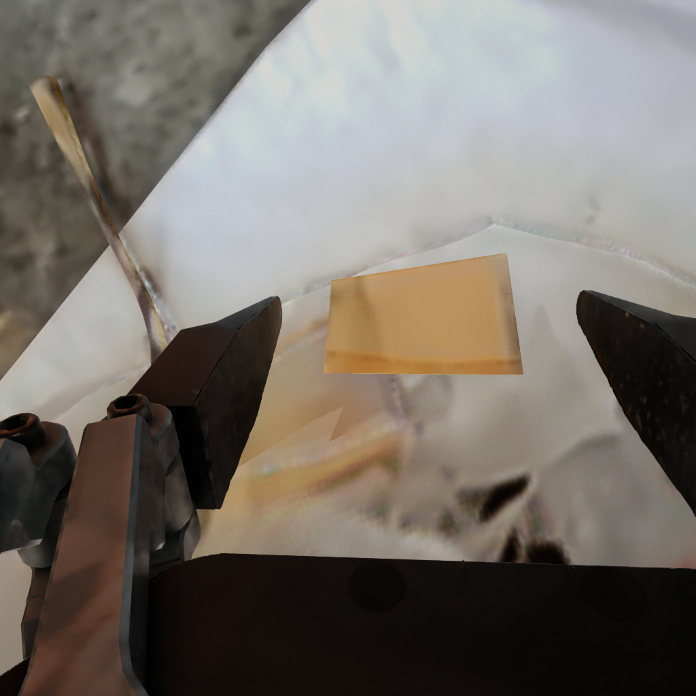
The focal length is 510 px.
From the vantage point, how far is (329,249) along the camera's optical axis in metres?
0.179

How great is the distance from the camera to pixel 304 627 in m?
0.040

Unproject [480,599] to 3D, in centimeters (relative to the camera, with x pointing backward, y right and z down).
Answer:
(-4.1, 1.1, 2.1)

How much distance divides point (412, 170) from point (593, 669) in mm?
164

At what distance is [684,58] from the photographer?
0.170m

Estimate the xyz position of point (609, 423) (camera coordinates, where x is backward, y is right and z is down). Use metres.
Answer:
(-0.126, 0.065, 0.019)

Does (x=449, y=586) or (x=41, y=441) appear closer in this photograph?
(x=449, y=586)

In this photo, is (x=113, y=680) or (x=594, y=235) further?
(x=594, y=235)

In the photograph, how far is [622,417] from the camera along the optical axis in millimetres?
127

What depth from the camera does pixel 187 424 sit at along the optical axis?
75 mm

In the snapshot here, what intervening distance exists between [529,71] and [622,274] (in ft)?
0.263

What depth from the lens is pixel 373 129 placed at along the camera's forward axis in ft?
0.585

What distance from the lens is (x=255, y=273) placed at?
0.181m

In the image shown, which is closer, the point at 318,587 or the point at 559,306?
the point at 318,587

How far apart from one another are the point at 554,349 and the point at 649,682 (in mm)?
109

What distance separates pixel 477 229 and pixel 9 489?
0.157m

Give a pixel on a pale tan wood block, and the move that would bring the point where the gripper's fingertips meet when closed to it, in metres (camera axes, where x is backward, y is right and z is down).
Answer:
(460, 302), offset (-0.002, 0.010, 0.001)

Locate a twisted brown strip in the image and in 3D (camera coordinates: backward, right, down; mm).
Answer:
[51,107], at (-180, -105, -86)

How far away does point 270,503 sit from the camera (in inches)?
5.05
